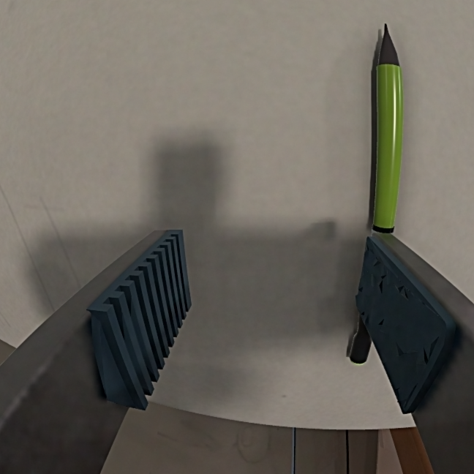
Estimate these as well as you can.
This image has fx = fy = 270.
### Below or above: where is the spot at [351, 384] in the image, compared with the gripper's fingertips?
The spot at [351, 384] appears below the gripper's fingertips in the image.

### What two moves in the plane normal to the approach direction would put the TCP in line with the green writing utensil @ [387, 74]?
Move 1.6 inches right and 2.5 inches up to align with the green writing utensil @ [387, 74].

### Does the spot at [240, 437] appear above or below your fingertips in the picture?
In the picture, the spot at [240, 437] is below the fingertips.

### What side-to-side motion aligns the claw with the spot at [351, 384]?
Best guess: 1.9 inches right.

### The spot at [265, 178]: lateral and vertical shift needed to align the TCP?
0.1 inches left and 0.9 inches up, then it's aligned.

